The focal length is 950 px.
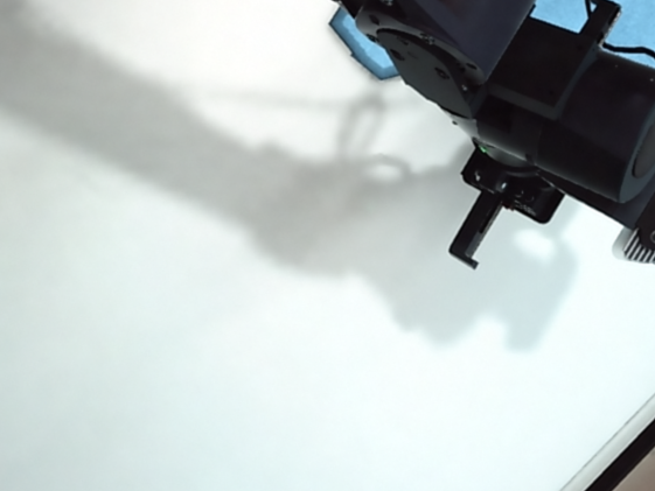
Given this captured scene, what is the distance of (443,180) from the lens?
69.7 cm

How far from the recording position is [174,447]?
0.667m

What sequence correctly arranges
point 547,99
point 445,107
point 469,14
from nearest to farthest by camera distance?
point 469,14 < point 547,99 < point 445,107

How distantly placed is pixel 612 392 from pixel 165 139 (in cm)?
38.4

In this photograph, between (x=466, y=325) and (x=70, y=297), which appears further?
(x=466, y=325)

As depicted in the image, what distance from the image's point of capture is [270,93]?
0.674 m

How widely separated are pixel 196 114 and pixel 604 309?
1.110 ft

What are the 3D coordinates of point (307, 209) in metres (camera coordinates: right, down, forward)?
(-0.014, -0.026, 0.680)

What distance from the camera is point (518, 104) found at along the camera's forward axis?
412 mm

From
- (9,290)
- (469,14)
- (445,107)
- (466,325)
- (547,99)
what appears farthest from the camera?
(466,325)

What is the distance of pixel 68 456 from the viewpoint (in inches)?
25.77

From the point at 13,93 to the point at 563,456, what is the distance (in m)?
0.476

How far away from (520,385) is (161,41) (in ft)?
1.187

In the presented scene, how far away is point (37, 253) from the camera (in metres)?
0.649

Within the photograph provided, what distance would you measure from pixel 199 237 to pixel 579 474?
1.104ft

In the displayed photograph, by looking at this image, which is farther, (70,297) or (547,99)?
(70,297)

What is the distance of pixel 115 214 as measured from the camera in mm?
657

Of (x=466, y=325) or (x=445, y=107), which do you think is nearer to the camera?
(x=445, y=107)

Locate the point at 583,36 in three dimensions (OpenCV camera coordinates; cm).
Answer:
(10.9, -8.9, 40.1)

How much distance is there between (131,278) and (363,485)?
22.3 cm

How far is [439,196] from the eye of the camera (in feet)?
2.287

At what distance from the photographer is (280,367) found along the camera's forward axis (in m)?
0.679

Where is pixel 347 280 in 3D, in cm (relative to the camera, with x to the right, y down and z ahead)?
(1.4, 2.5, 68.6)
